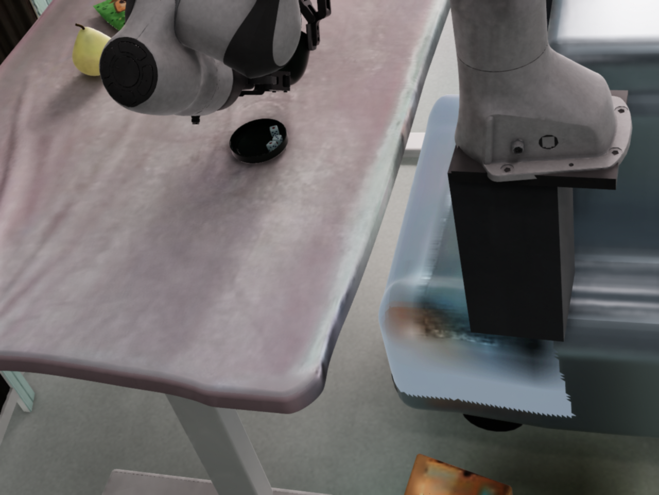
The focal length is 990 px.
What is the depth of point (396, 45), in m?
1.503
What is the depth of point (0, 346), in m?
1.227
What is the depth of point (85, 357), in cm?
118.7
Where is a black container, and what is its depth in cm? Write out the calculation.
Position in the image: (244, 143)
Edge pixels: (231, 150), (286, 132)
Size in the image = √((286 − 231)² + (150 − 132)²) = 58 px
Actual size ≈ 8.3 cm
Distance from the camera = focal length × actual size ÷ size in the image = 990 × 8.3 ÷ 58 = 141.7 cm
